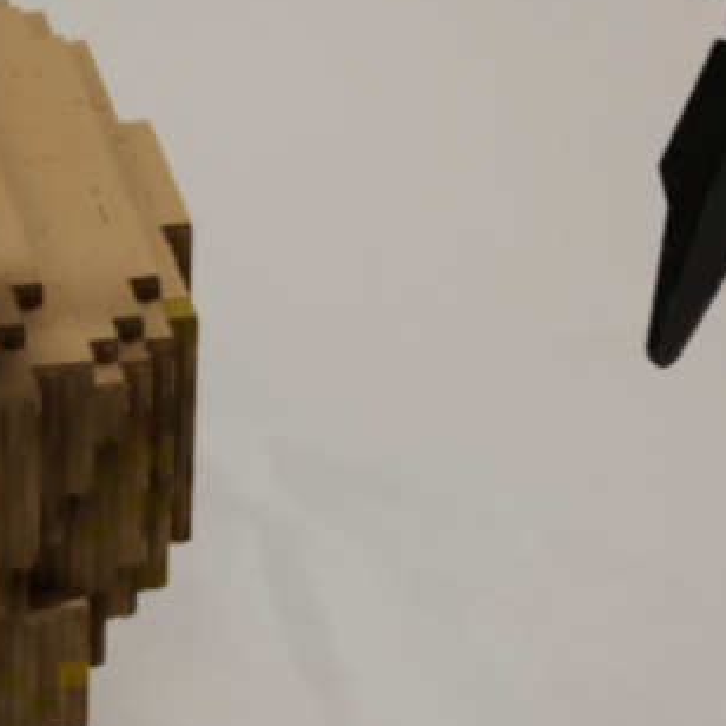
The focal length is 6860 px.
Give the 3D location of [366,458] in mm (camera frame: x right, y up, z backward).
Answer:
(1, -21, -1508)

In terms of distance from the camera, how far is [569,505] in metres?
1.497

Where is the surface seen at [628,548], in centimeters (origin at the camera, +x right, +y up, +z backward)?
(5.7, -4.0, -148.6)

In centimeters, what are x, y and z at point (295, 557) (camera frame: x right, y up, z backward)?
(-1.4, -4.2, -147.8)

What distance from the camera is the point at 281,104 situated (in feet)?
5.316

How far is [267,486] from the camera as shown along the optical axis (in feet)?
4.916

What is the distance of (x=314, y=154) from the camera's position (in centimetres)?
160.4

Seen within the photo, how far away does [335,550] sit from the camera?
1.481 meters

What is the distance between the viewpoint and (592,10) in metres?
1.659

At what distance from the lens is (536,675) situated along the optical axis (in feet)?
4.752

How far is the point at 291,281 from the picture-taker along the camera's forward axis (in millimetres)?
1562

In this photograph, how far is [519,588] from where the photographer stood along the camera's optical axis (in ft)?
4.832
